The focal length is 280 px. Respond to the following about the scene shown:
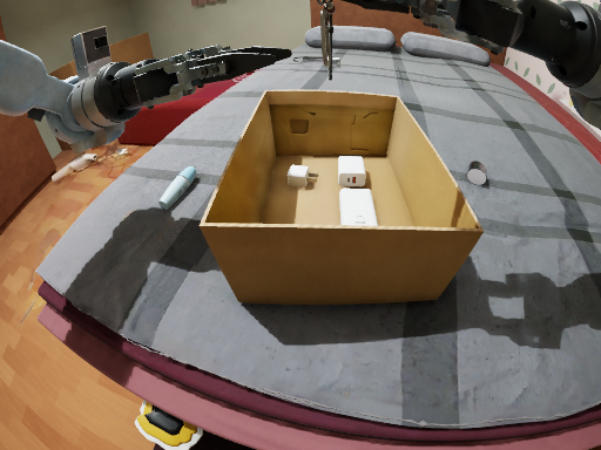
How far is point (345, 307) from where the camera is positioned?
0.27 m

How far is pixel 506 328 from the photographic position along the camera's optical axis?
0.23 meters

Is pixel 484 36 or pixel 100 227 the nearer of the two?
pixel 484 36

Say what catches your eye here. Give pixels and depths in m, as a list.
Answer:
- small white charger plug (296, 177): 0.400 m
- cosmetic tube (180, 182): 0.414 m
- brown cardboard box (427, 213): 0.297 m
- large white charger plug (349, 166): 0.401 m
- dark glossy rounded cap (473, 174): 0.400 m

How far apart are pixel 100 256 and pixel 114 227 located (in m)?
0.06

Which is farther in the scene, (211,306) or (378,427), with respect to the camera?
(211,306)

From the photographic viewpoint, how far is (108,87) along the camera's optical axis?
21.0cm

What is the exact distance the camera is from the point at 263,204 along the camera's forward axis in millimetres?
385

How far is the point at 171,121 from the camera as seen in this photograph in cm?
134.5

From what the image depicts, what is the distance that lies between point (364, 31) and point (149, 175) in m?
1.39

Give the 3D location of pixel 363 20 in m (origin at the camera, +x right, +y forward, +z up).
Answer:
(0.421, 1.467, 1.372)

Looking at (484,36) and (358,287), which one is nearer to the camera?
(484,36)

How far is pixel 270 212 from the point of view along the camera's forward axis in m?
0.38

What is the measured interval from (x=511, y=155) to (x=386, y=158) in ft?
1.01

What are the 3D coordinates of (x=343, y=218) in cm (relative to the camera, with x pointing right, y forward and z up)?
(5.3, 34.2, 0.8)

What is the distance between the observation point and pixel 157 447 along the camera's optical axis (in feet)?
1.52

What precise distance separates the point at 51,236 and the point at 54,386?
2.819 feet

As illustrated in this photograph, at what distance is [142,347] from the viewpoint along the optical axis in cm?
24.2
